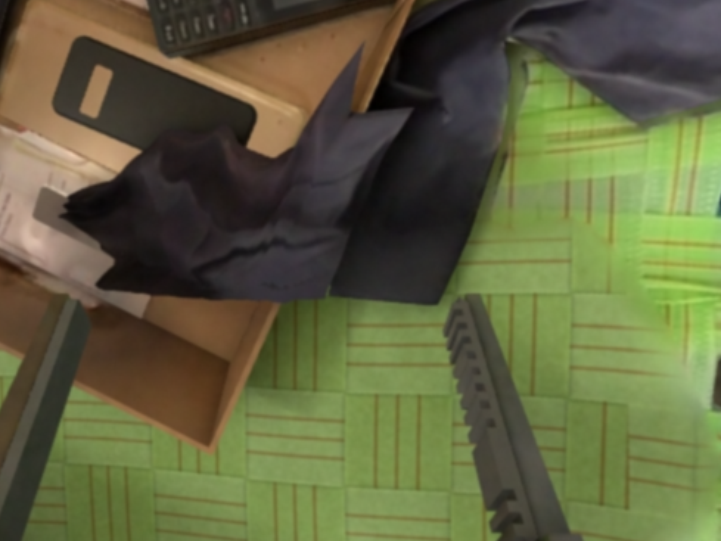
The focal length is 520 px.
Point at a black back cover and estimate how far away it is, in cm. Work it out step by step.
Pixel: (133, 109)
Opposite edges: (136, 148), (169, 70)
Span in the image = √((169 − 136)² + (148 − 70)²) = 85 px
True span ≈ 4.6 cm
Distance from the camera = focal length × true span ÷ span in the image = 520 × 4.6 ÷ 85 = 28.1 cm
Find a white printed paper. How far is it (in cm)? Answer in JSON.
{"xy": [15, 156], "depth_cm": 30.6}
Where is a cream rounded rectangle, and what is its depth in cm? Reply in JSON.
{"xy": [33, 81], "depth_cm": 30.0}
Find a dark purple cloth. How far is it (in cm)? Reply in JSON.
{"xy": [650, 24], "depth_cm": 21.8}
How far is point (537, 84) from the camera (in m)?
0.28
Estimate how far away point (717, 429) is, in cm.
27.1
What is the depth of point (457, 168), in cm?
25.8
